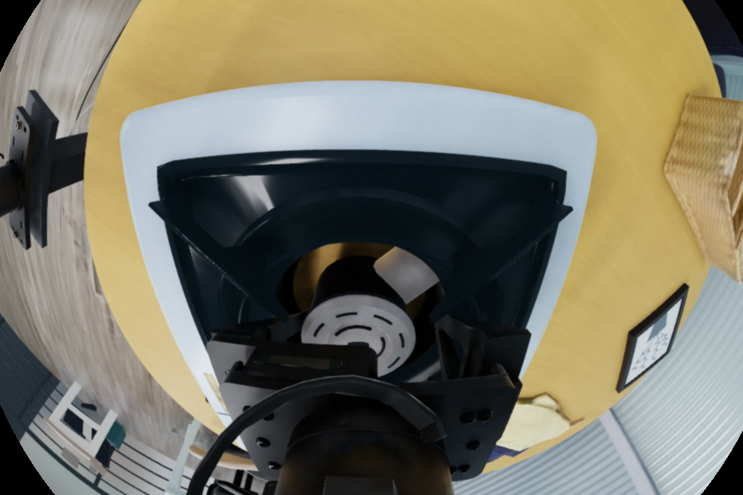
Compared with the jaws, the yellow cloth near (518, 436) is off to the right.
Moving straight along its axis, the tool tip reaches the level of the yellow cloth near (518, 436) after ten centimetres.
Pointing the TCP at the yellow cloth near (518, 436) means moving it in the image down.
